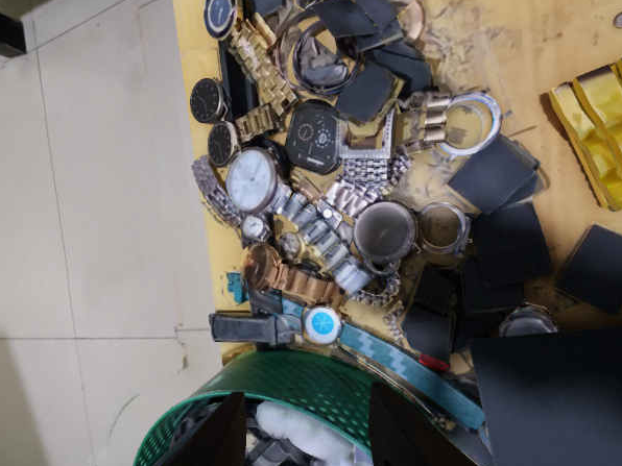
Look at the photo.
- Estimate the camera's range to the rose gold watch at pixel column 271, row 272. Use a full sentence.
- The rose gold watch at pixel column 271, row 272 appears at a camera distance of 9.8 in.
- How far away does the grey-faced metal watch at pixel column 376, row 231 sit from the point where this was shot? Use a full sentence.
- Relative to the camera, the grey-faced metal watch at pixel column 376, row 231 sits at a depth of 9.1 in.
- Along the viewing direction, how far away is the large white-faced watch at pixel column 250, row 186? Use a full sentence.
- The range from the camera to the large white-faced watch at pixel column 250, row 186 is 9.8 in.
- Please verify whether the lens is less than 5.1 in from the point at column 375, row 184.
- No
- Please tell me whether the point at column 471, row 316 or the point at column 384, row 459 is farther from the camera. Use a full sentence.
- From the camera's viewpoint, the farther of the point at column 471, row 316 and the point at column 384, row 459 is the point at column 471, row 316.
- Estimate how far from the lens the point at column 438, row 132 is. Use a full sentence.
- From the lens, the point at column 438, row 132 is about 8.4 in away.
- distance camera the point at column 618, row 388
Use a full sentence.
- From where the picture was taken, the point at column 618, row 388 is about 7.6 in away.
